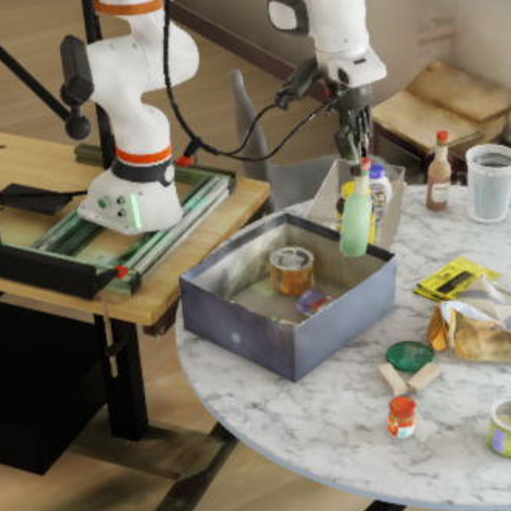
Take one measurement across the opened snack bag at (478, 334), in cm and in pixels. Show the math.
True size ≈ 8.5 cm
Endpoints: (471, 359), (484, 314)
Size in pixels = √((484 - 471)² + (359 - 314)²) = 47 px
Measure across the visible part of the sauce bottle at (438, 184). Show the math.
True size ≈ 15.8 cm
Endpoints: (436, 211), (442, 140)
Size in pixels = √((442 - 436)² + (211 - 140)²) = 71 px
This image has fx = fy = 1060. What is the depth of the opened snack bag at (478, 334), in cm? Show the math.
Depth = focal length · true size / size in pixels = 1060 · 8.5 / 47 = 191.7 cm
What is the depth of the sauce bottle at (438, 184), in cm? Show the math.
Depth = focal length · true size / size in pixels = 1060 · 15.8 / 71 = 235.9 cm
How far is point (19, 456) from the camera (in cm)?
258.9
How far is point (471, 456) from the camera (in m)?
1.71
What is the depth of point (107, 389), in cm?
262.3
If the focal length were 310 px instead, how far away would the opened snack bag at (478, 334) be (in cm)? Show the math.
Depth = focal length · true size / size in pixels = 310 · 8.5 / 47 = 56.1 cm
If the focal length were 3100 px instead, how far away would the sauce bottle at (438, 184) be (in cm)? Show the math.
Depth = focal length · true size / size in pixels = 3100 · 15.8 / 71 = 689.9 cm
